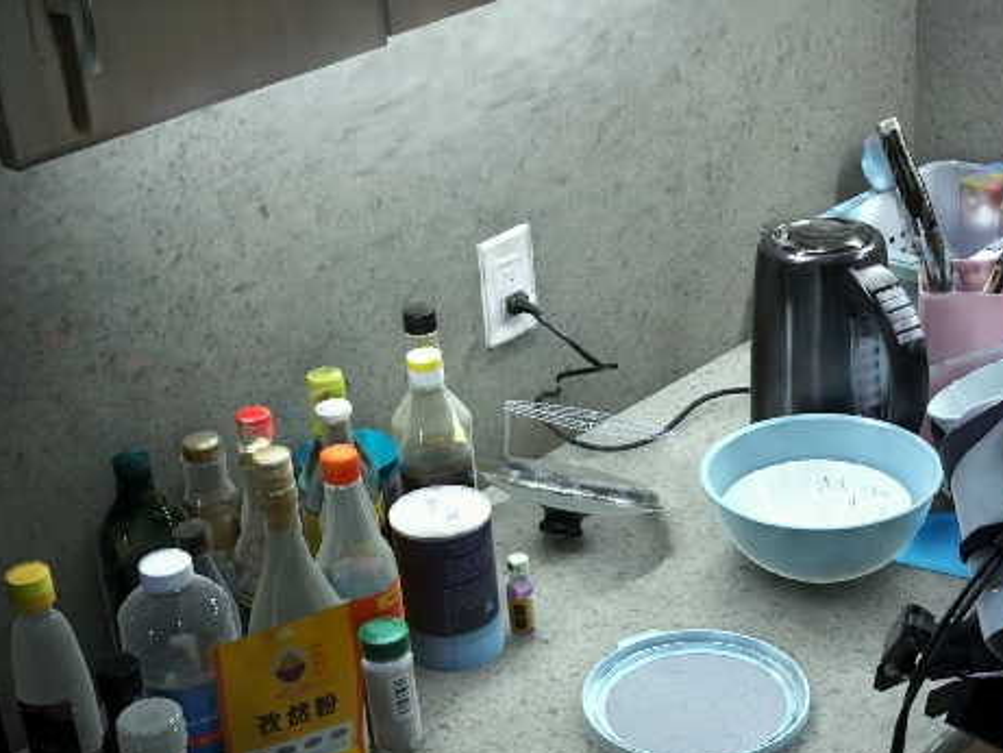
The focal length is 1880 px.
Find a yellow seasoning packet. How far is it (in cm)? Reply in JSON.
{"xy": [305, 743], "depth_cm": 145.6}
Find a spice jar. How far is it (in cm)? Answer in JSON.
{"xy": [397, 712], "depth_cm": 151.2}
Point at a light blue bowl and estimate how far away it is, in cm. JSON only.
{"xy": [871, 451], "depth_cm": 179.7}
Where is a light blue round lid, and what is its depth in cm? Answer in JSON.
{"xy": [664, 719], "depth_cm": 155.0}
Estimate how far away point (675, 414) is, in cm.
205.1
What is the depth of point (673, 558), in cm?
178.2
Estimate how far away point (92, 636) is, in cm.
160.7
